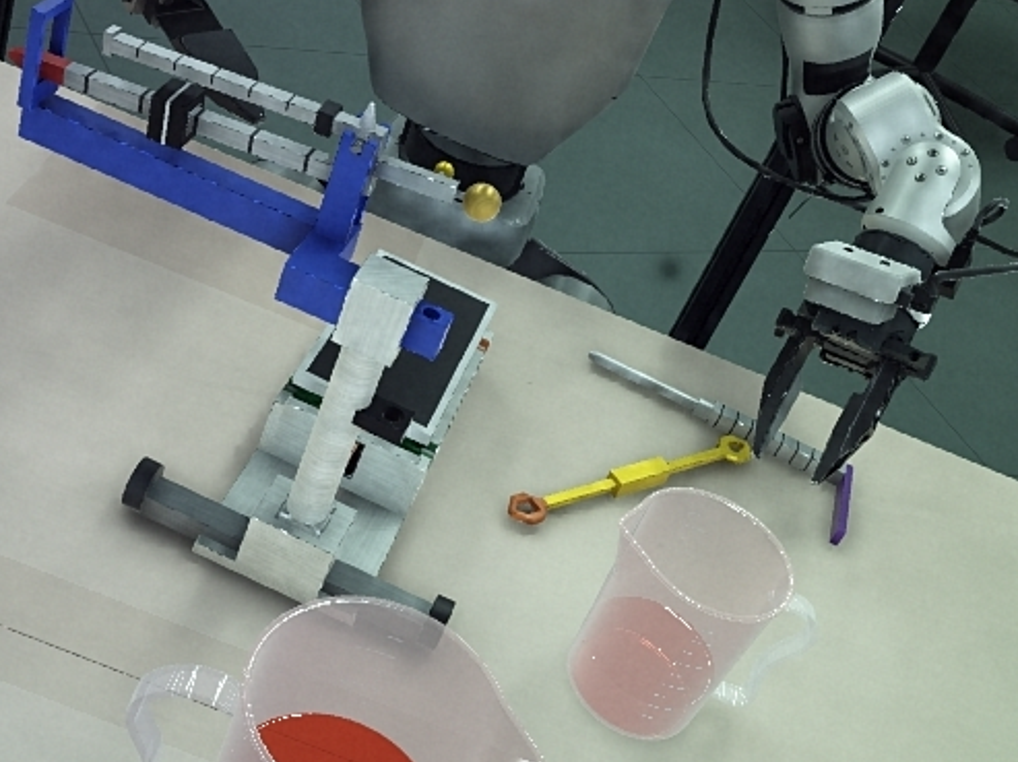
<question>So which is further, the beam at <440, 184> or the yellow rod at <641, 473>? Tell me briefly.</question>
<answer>Farther: the yellow rod</answer>
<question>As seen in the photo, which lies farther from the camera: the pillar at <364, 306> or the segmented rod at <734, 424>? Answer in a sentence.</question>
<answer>The segmented rod is more distant.</answer>
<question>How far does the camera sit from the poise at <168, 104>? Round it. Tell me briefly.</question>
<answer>About 58 cm from the camera.</answer>
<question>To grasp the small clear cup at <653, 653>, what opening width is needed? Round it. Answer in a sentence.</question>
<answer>It measures about 12 cm.</answer>
